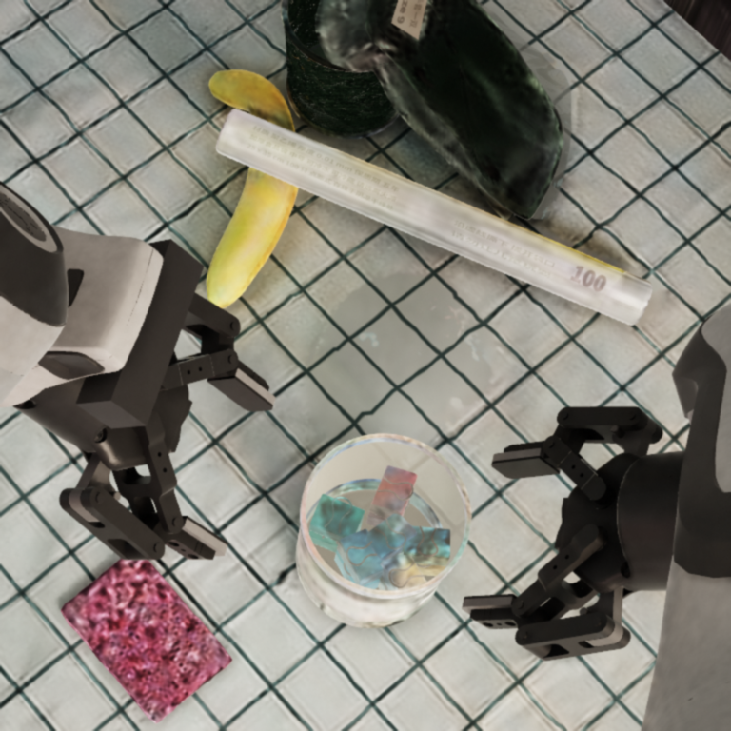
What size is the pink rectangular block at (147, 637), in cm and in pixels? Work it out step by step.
Actual size ~ 9.3 cm
Opposite edges: (97, 577), (194, 692)
Size in pixels = sqrt((194 - 97)**2 + (692 - 577)**2) = 150 px
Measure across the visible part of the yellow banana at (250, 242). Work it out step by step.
Actual size ~ 3.4 cm
Opposite edges: (224, 232), (272, 252)
Size in pixels = sqrt((272 - 224)**2 + (252 - 232)**2) = 52 px
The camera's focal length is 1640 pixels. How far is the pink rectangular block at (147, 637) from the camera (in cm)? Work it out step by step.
Depth = focal length * actual size / size in pixels = 1640 * 9.3 / 150 = 101.7 cm
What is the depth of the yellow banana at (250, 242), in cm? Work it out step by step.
Depth = focal length * actual size / size in pixels = 1640 * 3.4 / 52 = 107.2 cm
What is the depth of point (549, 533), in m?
1.049
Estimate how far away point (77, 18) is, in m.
1.184
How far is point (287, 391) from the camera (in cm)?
107.4
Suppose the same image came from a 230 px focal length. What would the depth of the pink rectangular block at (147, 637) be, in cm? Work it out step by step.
Depth = focal length * actual size / size in pixels = 230 * 9.3 / 150 = 14.3 cm
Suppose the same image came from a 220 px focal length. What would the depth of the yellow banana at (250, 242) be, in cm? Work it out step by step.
Depth = focal length * actual size / size in pixels = 220 * 3.4 / 52 = 14.4 cm
